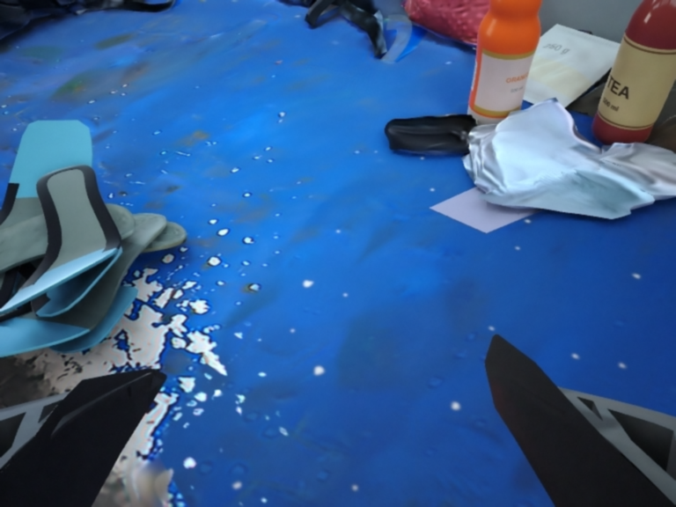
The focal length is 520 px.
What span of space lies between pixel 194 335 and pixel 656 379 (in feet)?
1.304

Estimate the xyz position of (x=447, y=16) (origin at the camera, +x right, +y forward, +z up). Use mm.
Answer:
(173, 818, 375)

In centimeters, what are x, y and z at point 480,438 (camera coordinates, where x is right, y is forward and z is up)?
(10.9, 39.8, -14.2)

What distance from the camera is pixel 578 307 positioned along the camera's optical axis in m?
0.479

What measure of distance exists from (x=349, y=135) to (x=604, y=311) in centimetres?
37.6

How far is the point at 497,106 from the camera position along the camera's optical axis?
2.061ft

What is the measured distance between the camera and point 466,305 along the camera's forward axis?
485 millimetres

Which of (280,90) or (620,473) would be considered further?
(280,90)

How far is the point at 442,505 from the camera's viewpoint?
0.366m

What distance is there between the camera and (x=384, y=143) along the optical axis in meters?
0.671

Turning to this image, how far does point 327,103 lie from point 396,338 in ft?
1.344

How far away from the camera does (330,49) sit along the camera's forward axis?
86.0 cm

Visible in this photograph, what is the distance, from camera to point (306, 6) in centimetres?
98.8

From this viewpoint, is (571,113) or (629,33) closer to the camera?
(629,33)

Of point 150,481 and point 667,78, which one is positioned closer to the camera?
point 150,481

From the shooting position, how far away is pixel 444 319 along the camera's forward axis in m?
0.475

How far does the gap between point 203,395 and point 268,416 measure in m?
0.060
